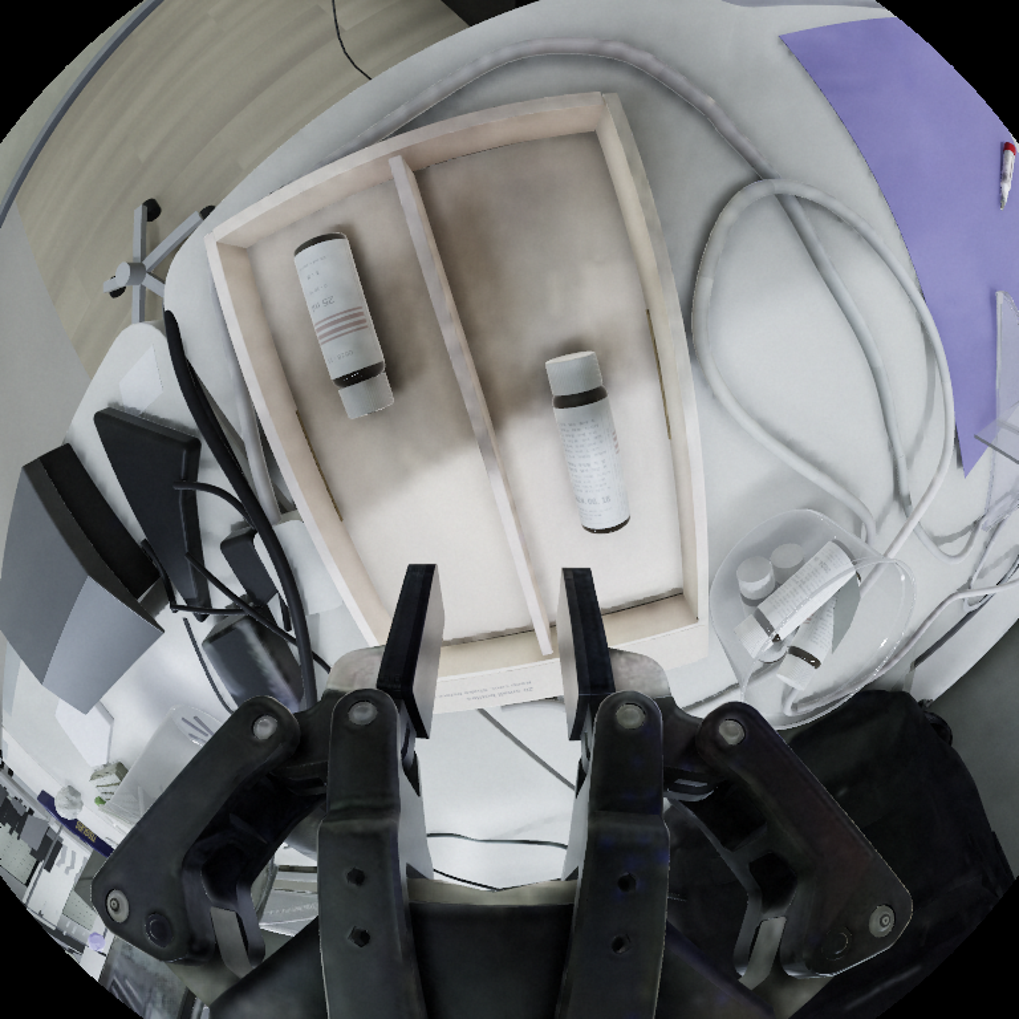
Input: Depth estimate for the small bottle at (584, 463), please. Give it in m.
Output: Roughly 0.175 meters
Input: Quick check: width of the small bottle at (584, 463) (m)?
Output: Roughly 0.023 meters
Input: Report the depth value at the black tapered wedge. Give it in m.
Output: Roughly 0.184 meters
